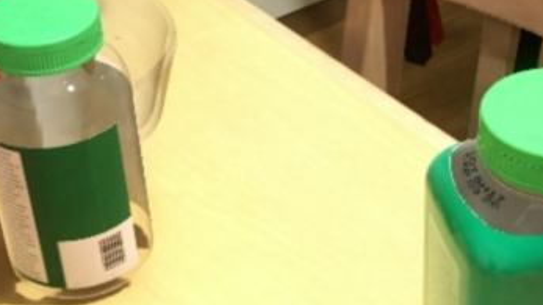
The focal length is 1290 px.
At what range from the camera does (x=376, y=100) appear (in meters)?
0.827

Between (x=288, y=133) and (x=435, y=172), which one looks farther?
(x=288, y=133)

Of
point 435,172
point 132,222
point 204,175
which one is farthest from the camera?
point 204,175

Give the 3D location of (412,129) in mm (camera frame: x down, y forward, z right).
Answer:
(-15, 801, 87)

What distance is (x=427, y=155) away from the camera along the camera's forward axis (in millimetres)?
778

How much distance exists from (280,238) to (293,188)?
0.045 metres

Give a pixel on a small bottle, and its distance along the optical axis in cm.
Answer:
(86, 183), 64.6 cm

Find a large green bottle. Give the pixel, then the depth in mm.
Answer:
(496, 261), 470 mm

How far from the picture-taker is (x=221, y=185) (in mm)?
767

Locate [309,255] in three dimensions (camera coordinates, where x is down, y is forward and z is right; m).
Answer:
(0.057, 0.713, 0.021)

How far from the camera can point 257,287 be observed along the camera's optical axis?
2.281 ft

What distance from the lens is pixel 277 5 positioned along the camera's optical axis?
2.373m

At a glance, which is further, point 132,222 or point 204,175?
point 204,175

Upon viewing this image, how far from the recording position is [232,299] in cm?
68.9

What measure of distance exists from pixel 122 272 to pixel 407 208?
0.552ft

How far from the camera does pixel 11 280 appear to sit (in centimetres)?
71.1

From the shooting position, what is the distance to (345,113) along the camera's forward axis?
2.684 feet

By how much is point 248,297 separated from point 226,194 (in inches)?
3.52

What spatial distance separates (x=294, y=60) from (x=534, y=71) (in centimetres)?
38.2
